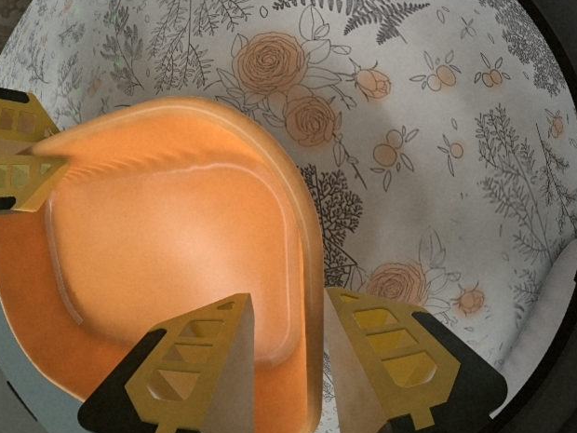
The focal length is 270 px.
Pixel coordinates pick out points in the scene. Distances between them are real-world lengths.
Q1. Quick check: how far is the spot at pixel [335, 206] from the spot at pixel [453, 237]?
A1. 0.071 meters.

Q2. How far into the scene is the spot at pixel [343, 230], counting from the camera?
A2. 0.139 meters.

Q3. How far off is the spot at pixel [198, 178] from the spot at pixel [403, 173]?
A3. 0.111 meters.

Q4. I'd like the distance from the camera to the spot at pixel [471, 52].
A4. 0.109 meters.

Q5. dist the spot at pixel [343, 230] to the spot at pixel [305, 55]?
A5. 0.098 meters.

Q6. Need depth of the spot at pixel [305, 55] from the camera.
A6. 0.126 meters.

